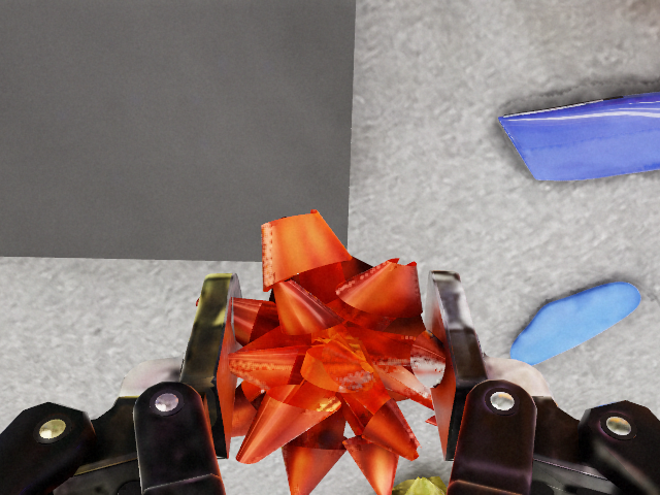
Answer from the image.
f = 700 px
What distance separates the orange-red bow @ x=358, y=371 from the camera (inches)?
It's roughly 5 inches from the lens.
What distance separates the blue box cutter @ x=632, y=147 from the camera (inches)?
It's roughly 11 inches from the lens.
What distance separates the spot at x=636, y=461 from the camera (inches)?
It's roughly 4 inches from the lens.
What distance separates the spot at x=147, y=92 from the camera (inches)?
It's roughly 9 inches from the lens.
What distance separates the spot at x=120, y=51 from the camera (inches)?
It's roughly 8 inches from the lens.
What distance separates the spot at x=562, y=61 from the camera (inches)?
It's roughly 11 inches from the lens.
